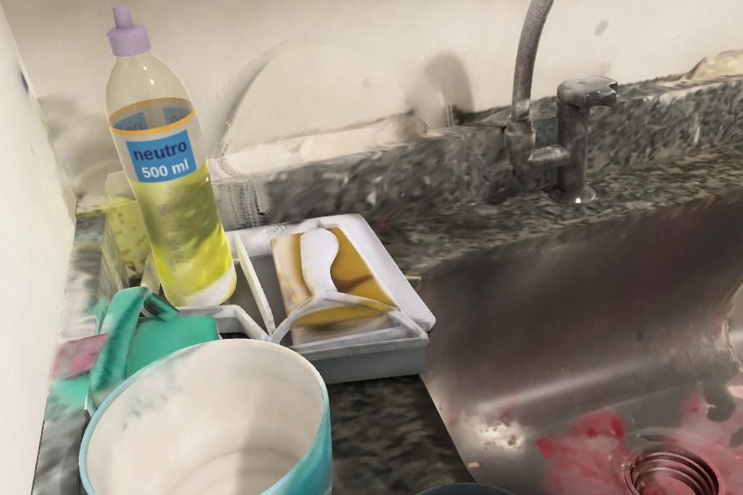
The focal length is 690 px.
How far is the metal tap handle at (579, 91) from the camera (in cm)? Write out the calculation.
True size ≈ 5.2 cm
Edges: (556, 91), (617, 91)
Size in pixels = 617 − 556 = 61 px
Distance = focal length × true size / size in pixels = 690 × 5.2 / 61 = 58.8 cm
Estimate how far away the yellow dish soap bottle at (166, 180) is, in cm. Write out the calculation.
True size ≈ 5.7 cm
Edges: (133, 192), (208, 167)
Size in pixels = √((208 − 133)² + (192 − 167)²) = 79 px
Distance = focal length × true size / size in pixels = 690 × 5.7 / 79 = 49.8 cm
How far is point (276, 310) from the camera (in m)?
0.561
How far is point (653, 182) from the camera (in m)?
0.693
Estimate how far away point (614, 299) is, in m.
0.694
